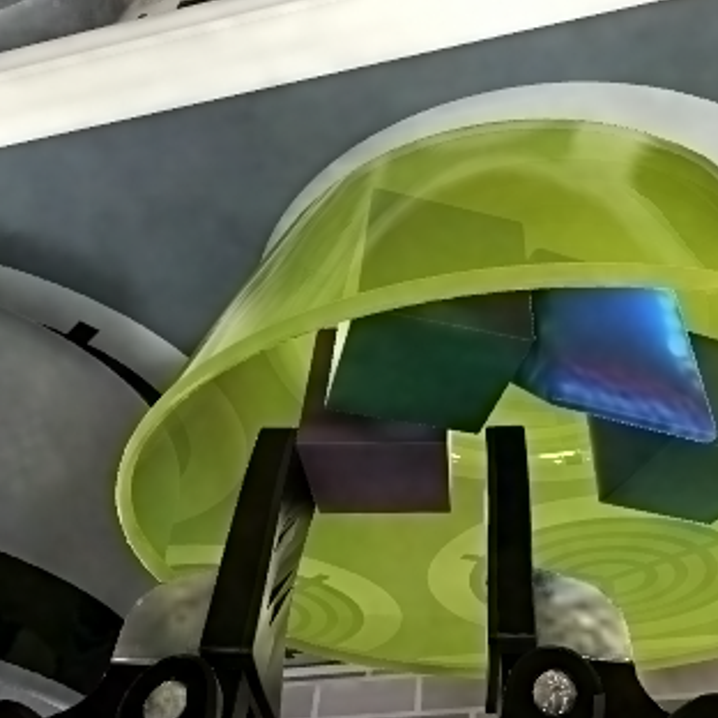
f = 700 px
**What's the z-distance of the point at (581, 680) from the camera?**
about 3.4 in

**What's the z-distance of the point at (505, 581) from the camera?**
about 3.9 in

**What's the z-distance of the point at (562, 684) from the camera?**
about 3.4 in

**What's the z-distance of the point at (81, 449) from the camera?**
about 5.5 in

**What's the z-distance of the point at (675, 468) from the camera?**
about 4.6 in

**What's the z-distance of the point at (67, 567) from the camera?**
about 5.2 in

